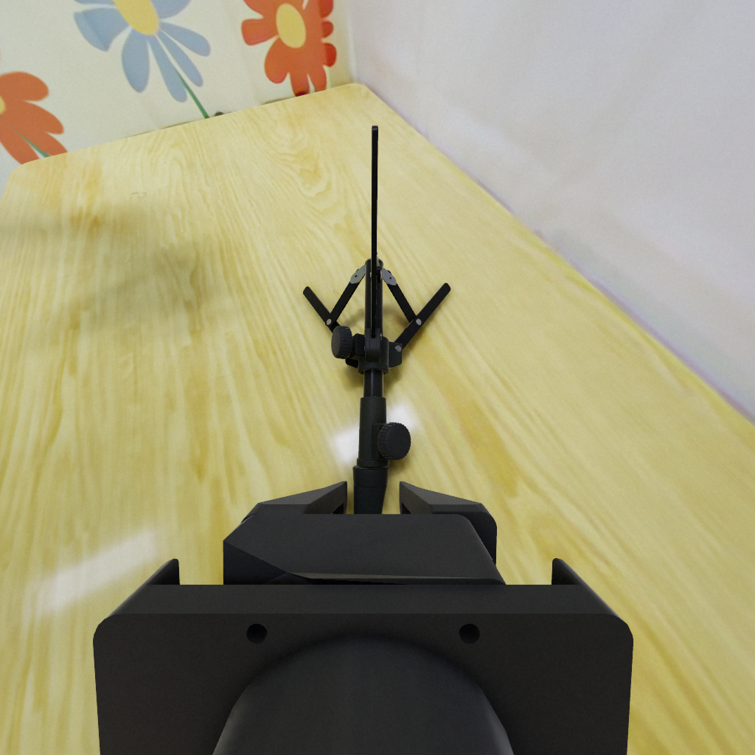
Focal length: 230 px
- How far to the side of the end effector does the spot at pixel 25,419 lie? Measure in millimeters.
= left 294
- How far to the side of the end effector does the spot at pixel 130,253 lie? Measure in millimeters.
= left 291
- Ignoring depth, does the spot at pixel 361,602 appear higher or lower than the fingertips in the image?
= Lower
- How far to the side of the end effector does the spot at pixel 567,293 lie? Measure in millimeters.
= right 189
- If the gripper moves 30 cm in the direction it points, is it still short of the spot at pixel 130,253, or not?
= Nope
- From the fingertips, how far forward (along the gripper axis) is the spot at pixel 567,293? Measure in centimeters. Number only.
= 8.9
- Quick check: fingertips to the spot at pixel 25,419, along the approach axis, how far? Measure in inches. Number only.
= 2.0
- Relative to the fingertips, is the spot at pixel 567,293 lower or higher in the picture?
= Higher
